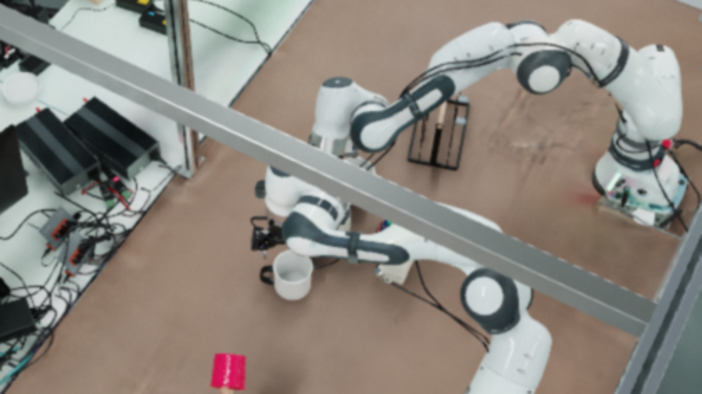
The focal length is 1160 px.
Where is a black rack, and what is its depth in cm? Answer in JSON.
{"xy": [434, 149], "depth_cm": 297.4}
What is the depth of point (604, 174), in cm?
295.1
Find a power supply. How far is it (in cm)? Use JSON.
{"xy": [117, 142], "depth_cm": 303.2}
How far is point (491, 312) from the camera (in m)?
2.083
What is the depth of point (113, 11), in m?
3.397
